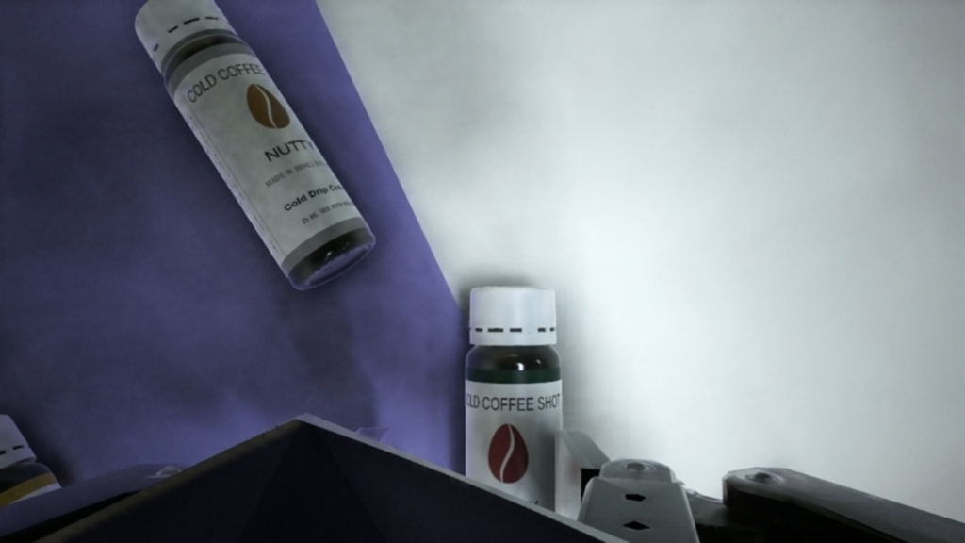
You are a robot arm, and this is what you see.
Q1. how much further forward from the gripper tips to the point at x=144, y=130
Use metres.
A1. approximately 0.02 m

Q2. In order to align with the point at x=889, y=493, should the arm translate left or right?
A2. right

Q3. Sighting down the gripper, is the point at x=152, y=384 within 0.04 m of that line?
A3. no

Q4. How far in front of the tool tip does the point at x=152, y=384 sit along the tool axis, ignoring sideways offset in metres?
A4. approximately 0.02 m

Q5. Which way is the point at x=144, y=130, left or right of the gripper jaws?
A5. left

